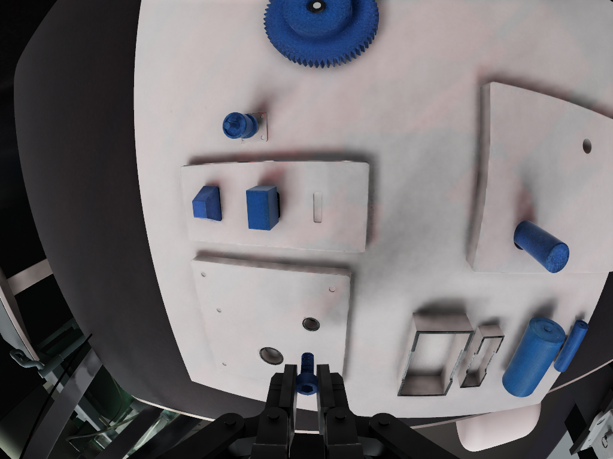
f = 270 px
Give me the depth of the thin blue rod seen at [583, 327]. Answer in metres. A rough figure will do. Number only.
0.12
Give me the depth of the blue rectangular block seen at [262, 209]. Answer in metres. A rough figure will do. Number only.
0.14
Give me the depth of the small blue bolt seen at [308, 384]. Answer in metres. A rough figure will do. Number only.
0.13
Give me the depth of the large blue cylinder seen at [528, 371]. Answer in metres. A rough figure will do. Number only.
0.13
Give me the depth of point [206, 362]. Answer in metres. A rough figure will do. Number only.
0.23
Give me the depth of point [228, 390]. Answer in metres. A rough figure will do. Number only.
0.23
